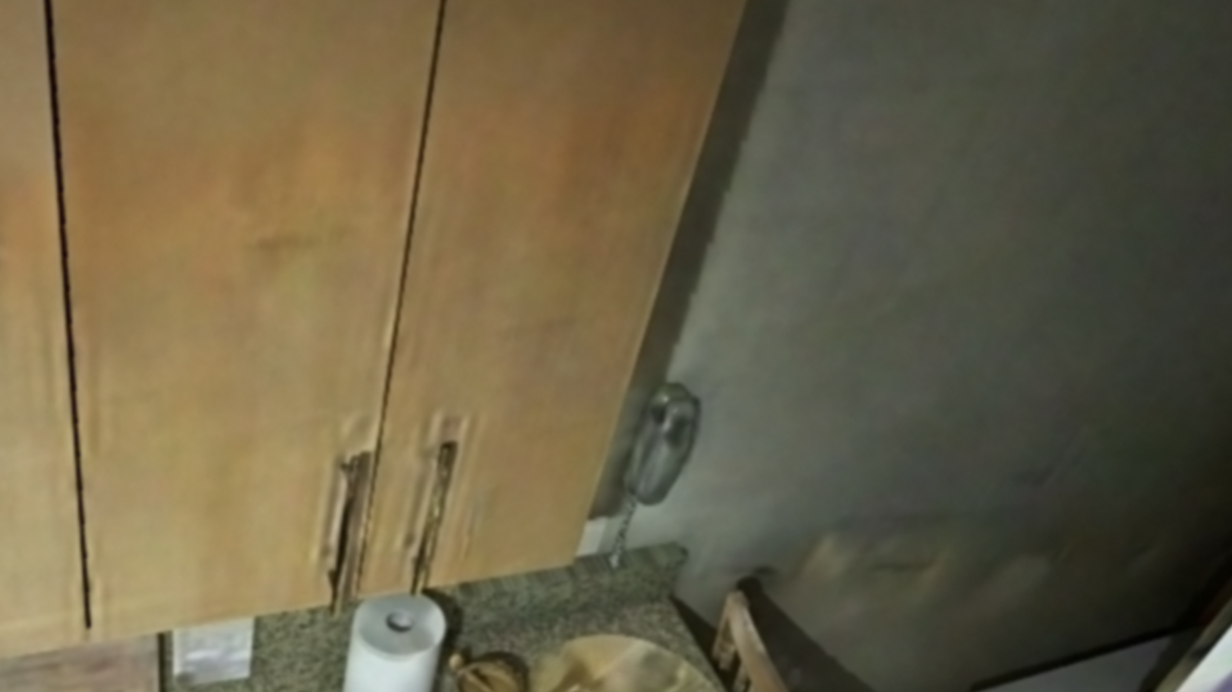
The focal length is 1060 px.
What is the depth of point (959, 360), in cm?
202.0
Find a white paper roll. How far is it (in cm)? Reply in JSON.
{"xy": [377, 674], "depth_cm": 155.4}
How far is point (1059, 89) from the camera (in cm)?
167.4
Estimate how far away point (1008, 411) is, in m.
2.211
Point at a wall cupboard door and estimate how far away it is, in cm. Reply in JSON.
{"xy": [568, 73], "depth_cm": 90.4}
